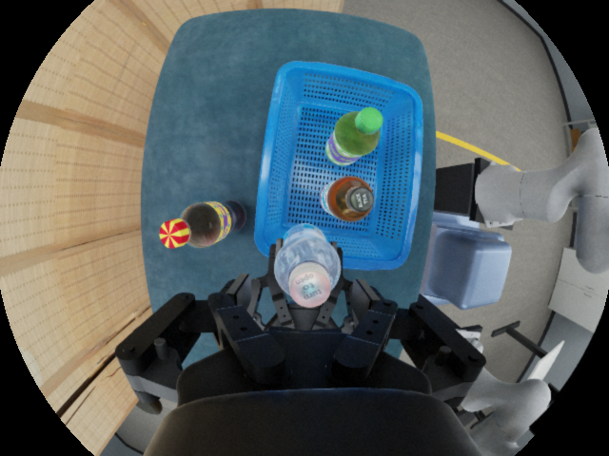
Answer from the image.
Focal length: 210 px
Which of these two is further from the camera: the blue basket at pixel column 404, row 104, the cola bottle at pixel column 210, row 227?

the blue basket

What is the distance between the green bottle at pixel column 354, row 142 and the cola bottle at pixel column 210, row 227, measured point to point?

213 mm

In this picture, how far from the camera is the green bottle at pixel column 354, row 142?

259 mm

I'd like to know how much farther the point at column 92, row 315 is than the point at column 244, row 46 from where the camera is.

226 mm

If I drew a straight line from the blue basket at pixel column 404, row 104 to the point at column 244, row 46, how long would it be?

399 mm

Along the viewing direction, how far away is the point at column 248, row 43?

372 mm

